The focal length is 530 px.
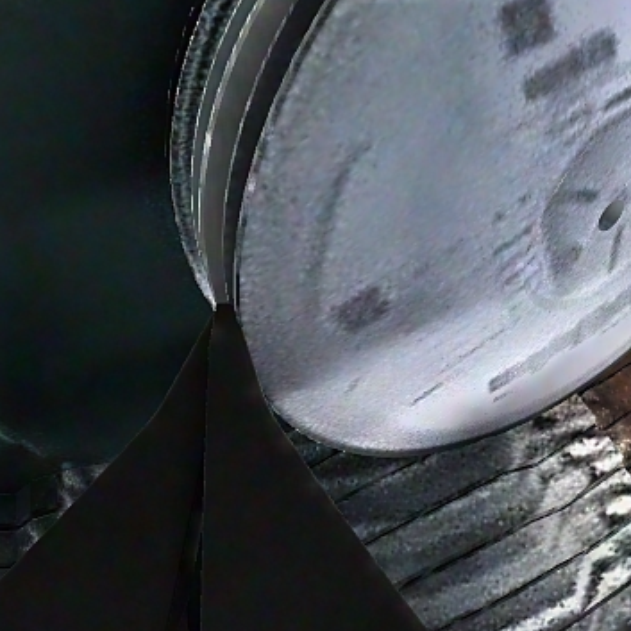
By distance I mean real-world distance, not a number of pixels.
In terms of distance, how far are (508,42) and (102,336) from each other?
14.0cm

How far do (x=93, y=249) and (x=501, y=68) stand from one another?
113mm

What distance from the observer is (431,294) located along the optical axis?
0.335ft

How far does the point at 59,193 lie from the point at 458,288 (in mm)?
98

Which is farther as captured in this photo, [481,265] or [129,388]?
[129,388]

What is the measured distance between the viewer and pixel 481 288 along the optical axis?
0.107m

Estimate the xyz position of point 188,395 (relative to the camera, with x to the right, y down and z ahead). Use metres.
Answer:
(-0.017, 0.012, 0.073)

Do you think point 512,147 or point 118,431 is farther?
point 118,431

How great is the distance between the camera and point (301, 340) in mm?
98

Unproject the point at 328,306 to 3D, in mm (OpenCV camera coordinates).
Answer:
(2, -2, 94)

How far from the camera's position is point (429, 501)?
0.159 metres

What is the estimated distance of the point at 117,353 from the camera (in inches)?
6.50

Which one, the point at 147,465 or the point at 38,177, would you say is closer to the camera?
the point at 147,465

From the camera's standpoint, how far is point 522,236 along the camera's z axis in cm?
10.1

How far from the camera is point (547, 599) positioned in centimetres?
13.3

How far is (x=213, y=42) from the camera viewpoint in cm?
8.6

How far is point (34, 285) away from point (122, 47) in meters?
0.073
